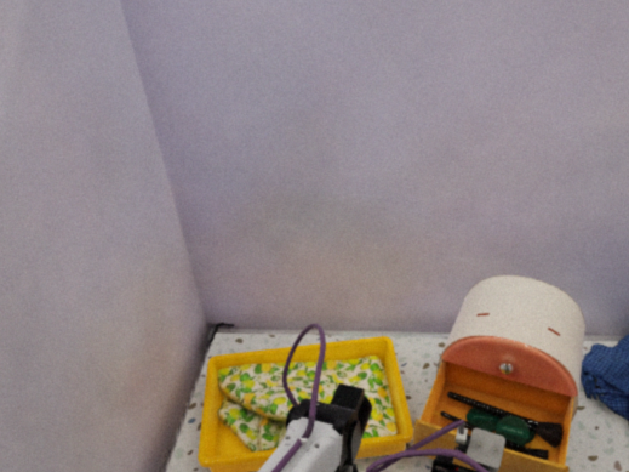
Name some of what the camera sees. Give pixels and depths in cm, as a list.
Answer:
- green round powder puff [508,424]: 92.1 cm
- black makeup brush [556,433]: 90.1 cm
- yellow tray [217,438]: 108.9 cm

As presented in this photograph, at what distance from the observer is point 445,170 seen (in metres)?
1.04

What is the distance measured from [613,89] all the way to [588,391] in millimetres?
568

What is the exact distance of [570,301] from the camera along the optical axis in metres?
0.98

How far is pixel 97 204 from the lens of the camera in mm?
875

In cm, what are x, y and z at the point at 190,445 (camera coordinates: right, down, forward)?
(-23.0, 39.2, 108.5)

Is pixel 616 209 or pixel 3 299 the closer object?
pixel 3 299

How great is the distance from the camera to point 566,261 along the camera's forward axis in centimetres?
112.9

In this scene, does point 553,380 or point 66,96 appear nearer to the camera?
point 66,96

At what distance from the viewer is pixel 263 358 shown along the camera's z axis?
1.18m

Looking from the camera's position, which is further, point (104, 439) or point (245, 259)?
point (245, 259)

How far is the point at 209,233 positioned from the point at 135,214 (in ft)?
0.72

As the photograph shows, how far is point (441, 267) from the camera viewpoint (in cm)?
117.5

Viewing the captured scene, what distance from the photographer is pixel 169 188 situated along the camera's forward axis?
1132 mm

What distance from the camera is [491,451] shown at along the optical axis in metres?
0.70

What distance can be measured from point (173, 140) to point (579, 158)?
0.73 meters

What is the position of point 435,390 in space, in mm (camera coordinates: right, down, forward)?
(203, 258, 956)

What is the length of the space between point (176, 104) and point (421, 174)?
454mm
